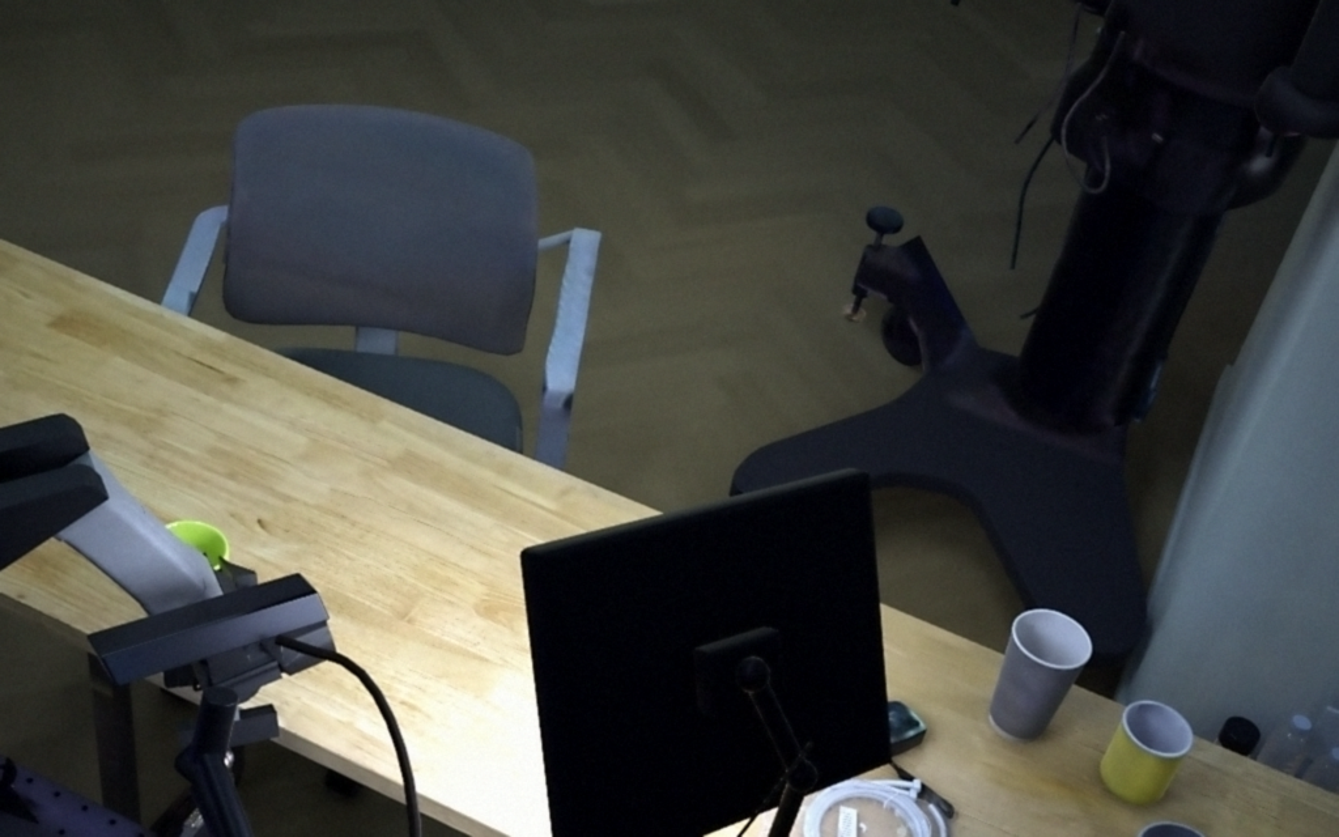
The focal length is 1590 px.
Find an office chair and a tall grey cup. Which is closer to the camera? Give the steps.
Office chair: pixel (332, 204), depth ≈ 237.4 cm
Tall grey cup: pixel (1025, 687), depth ≈ 168.3 cm
Comparison: 168.3 < 237.4
Answer: tall grey cup
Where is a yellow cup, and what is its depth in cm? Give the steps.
Pixel: (1148, 774)
Edges: (1122, 800), (1168, 707)
Span in the image = sqrt((1168 - 1122)^2 + (800 - 707)^2) = 104 px
True span ≈ 11.0 cm
Distance from the camera = focal length * true span / span in the image = 1590 * 11.0 / 104 = 168.2 cm
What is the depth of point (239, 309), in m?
2.42
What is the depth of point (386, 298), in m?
2.46
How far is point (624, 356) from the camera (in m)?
3.39
